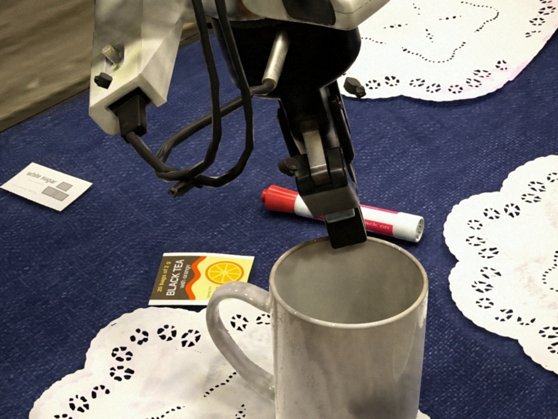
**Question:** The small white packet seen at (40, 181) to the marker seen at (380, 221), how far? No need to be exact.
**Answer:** The distance is about 26cm.

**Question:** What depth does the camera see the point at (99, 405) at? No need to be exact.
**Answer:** Maybe 107cm.

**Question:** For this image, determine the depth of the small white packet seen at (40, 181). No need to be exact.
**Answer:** Approximately 127cm.

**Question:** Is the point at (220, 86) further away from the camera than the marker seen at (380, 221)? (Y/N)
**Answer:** Y

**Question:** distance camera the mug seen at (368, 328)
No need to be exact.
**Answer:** Its depth is about 93cm.

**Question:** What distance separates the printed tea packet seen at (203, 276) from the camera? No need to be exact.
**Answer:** About 117cm.

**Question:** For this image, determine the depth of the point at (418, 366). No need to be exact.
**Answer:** It's about 98cm away.

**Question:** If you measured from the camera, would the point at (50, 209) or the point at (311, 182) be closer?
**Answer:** The point at (311, 182), it seems.

